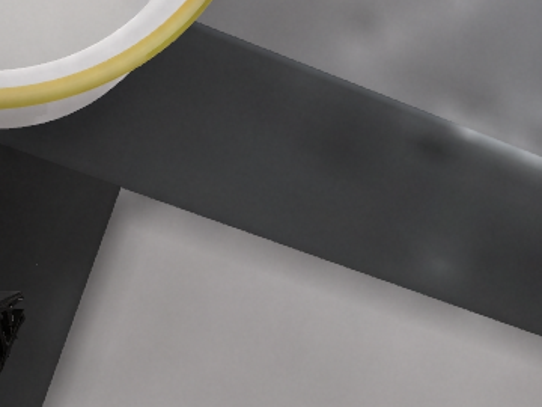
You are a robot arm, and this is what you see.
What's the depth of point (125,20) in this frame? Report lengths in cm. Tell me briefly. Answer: Looking through the camera, point (125,20) is about 28.5 cm away.
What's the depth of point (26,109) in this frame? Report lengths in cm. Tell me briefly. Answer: Looking through the camera, point (26,109) is about 23.9 cm away.
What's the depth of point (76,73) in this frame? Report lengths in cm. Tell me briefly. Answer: Looking through the camera, point (76,73) is about 19.8 cm away.
